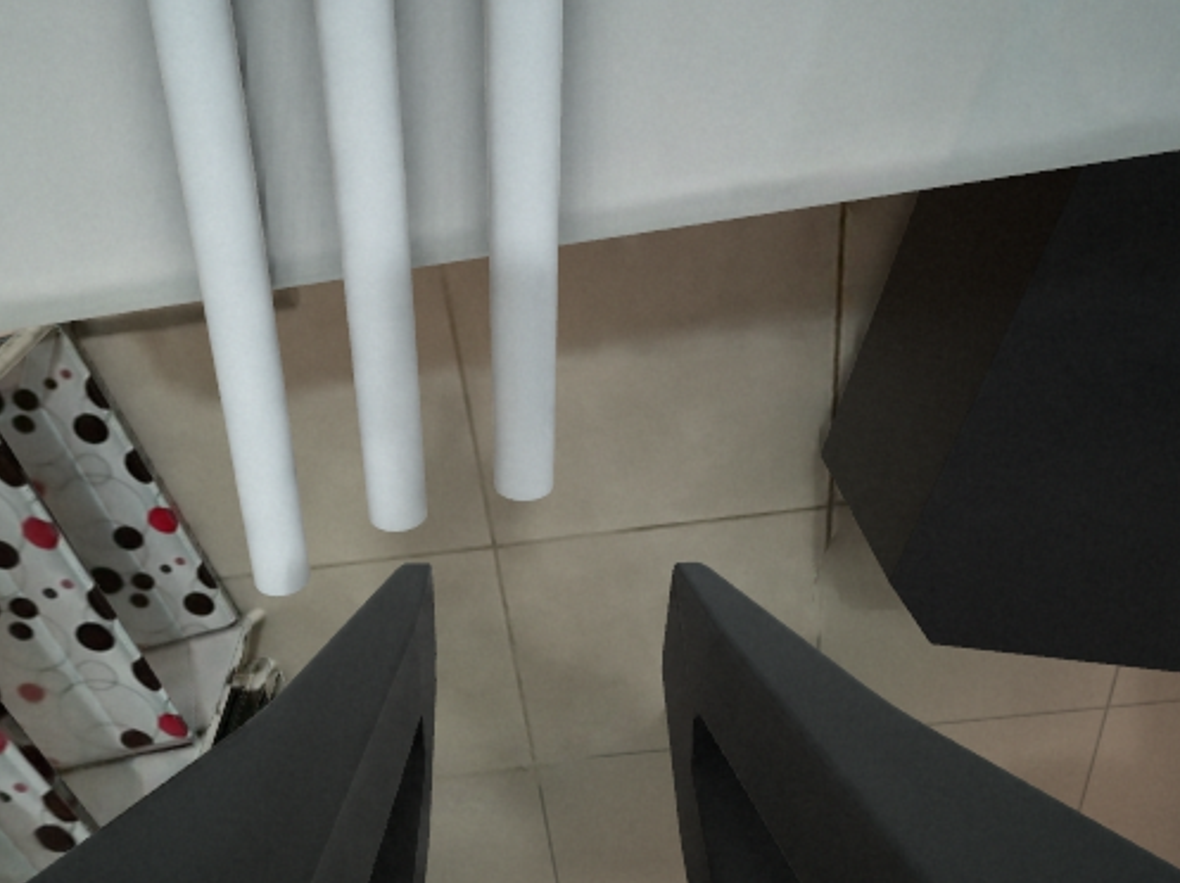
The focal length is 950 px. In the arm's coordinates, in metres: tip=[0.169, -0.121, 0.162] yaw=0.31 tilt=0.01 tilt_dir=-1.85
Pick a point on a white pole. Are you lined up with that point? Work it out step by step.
White pole: pixel (274, 525)
Going straight down, the gripper lands at: (533, 341)
Gap right in the picture ≈ -0.046 m
Gap up in the picture ≈ -0.036 m
Picture right, in the arm's axes = (cos(yaw), sin(yaw)) = (cos(0.31), sin(0.31)) = (0.952, 0.305)
Picture up, in the arm's axes = (-sin(yaw), cos(yaw)) = (-0.305, 0.952)
Move = gap right × picture right + gap up × picture up = -0.046 × (0.952, 0.305) + (-0.036) × (-0.305, 0.952) = (-0.033, -0.048) m
New position = tip + move = (0.169, -0.121) + (-0.033, -0.048) = (0.136, -0.169) m
Length of the move = √((-0.033)² + (-0.048)²) = 0.058 m
Lined up (within 0.02 m)? 0.058 ≥ 0.02, so no
